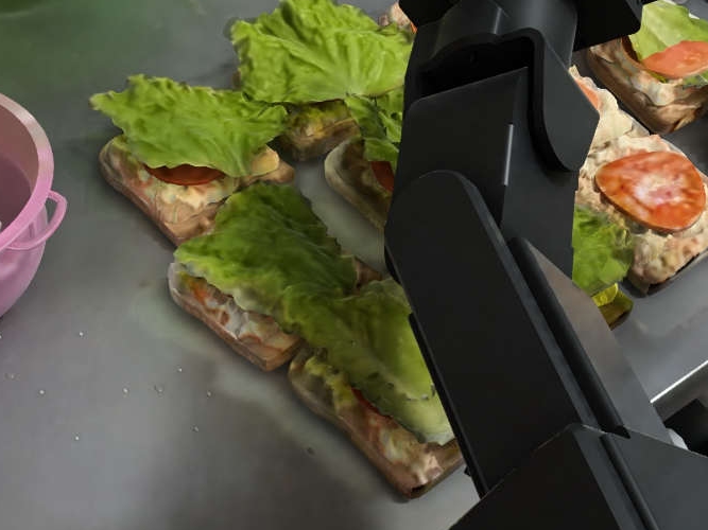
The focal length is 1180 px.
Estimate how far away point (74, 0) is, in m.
0.831
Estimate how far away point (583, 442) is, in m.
0.342
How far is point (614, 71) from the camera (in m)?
0.794
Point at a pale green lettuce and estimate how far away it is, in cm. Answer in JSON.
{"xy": [669, 29], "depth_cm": 79.3}
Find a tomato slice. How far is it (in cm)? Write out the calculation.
Position in the image: (627, 182)
Opposite edges: (597, 191), (704, 191)
Span in the image = 704 − 597 = 107 px
Actual span ≈ 6.4 cm
Depth = focal length × actual span / span in the image = 1180 × 6.4 / 107 = 70.6 cm
